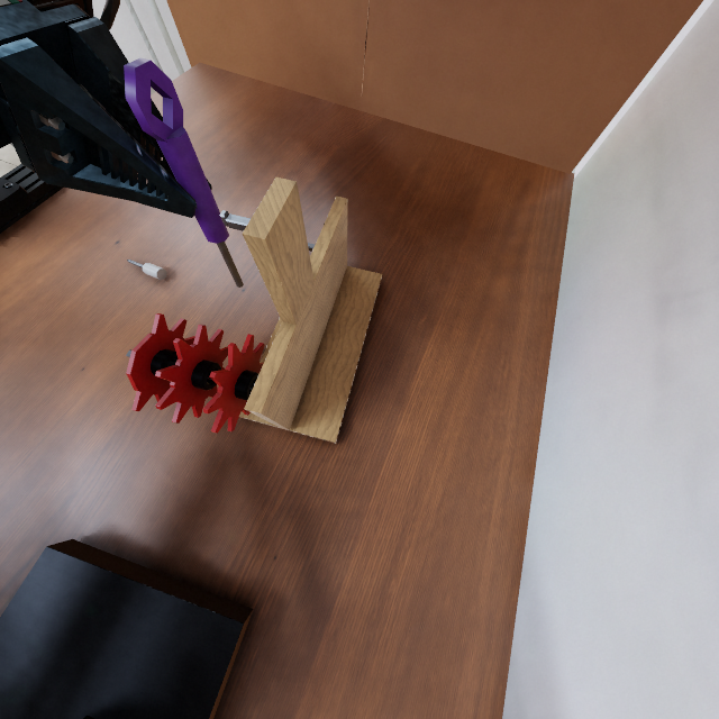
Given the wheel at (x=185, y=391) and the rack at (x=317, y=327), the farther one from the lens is the rack.
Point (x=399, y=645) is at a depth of 20.7 centimetres.
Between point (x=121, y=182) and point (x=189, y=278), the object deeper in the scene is point (x=189, y=278).
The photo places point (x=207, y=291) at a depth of 32.6 centimetres.
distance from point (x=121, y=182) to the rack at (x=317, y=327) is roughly 16.7 centimetres
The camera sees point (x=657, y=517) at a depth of 15.2 centimetres.
